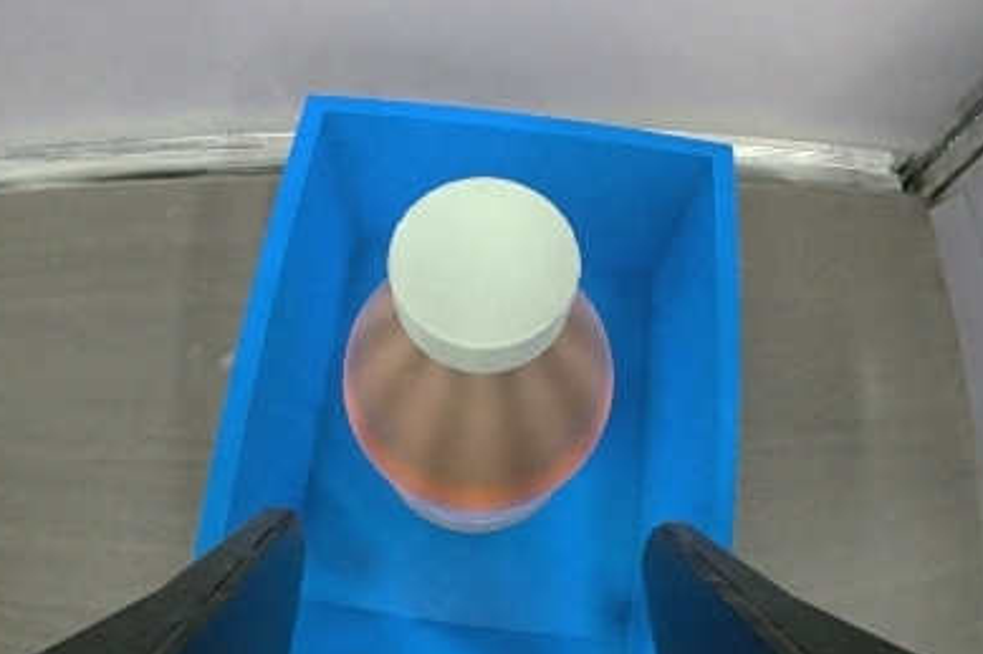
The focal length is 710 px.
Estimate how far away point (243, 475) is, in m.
0.221
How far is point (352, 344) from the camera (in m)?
0.192
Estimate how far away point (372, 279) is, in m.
0.342
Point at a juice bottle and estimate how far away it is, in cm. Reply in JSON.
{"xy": [514, 349], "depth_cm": 12.9}
